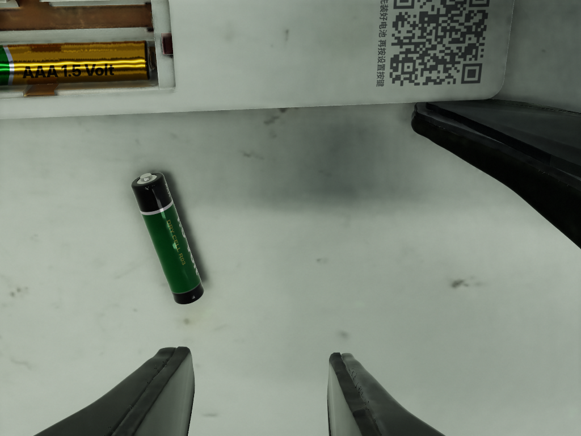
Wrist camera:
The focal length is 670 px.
The depth of the green battery located at 154,218 is 198 millimeters.
Taking depth into account, the green battery located at 154,218 and the spot at pixel 387,4 are 90 millimeters apart.
Measured from the camera, the spot at pixel 467,61 is 177 millimeters away.
Judging by eye, the spot at pixel 387,4 is 168 millimeters from the camera.
Given the spot at pixel 404,412 and the spot at pixel 480,112, the farther one from the lens is the spot at pixel 480,112.
Judging by eye, the spot at pixel 260,107 is 176 millimeters from the camera.
Relative to the camera, the spot at pixel 455,92 is deeper than the spot at pixel 337,381 by 55 millimeters.
